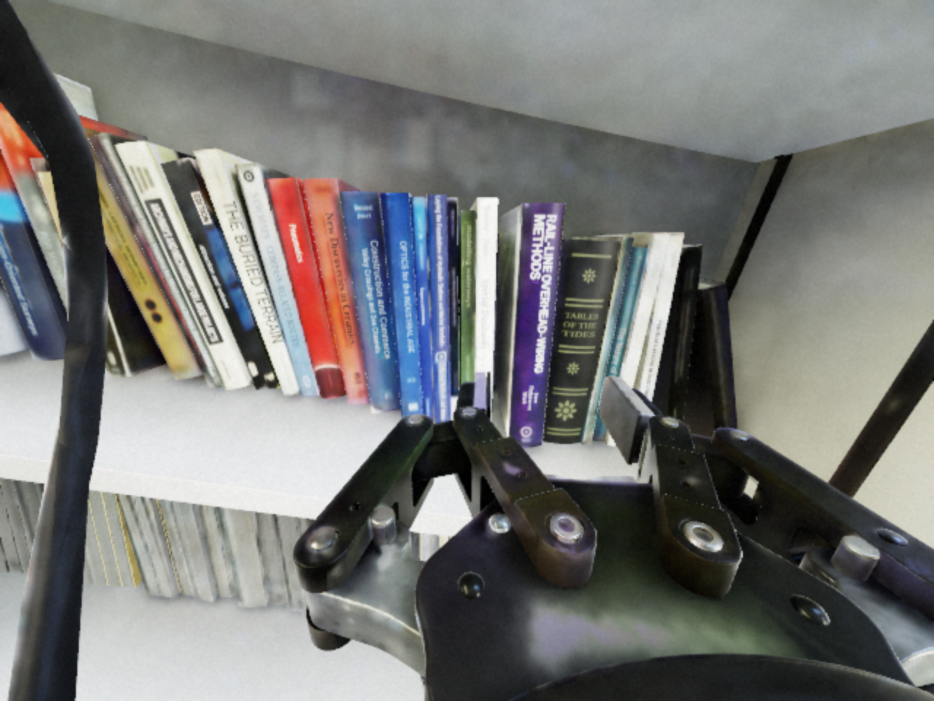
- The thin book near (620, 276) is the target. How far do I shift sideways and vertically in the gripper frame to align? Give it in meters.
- In the gripper's own frame, pointing the fingers straight at the thin book near (620, 276) calls for a shift of 0.104 m to the right and 0.032 m up.
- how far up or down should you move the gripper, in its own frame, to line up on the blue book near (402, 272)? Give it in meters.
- The gripper should go 0.038 m up.
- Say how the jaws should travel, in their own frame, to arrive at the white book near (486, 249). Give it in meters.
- In the end effector's own frame, reaching the white book near (486, 249) takes a move of 0.029 m to the left, 0.058 m up and 0.173 m forward.
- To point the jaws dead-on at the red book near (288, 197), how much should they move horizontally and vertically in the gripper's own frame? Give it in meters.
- You'd move 0.215 m to the left and 0.103 m up.
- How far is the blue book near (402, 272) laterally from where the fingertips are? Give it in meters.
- Probably 0.108 m to the left.
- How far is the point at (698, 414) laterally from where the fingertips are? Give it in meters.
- Probably 0.245 m to the right.
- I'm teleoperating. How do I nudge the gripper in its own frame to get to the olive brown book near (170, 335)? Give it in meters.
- Measured from the fingertips in the gripper frame, the olive brown book near (170, 335) lies 0.353 m to the left, 0.027 m down and 0.161 m forward.
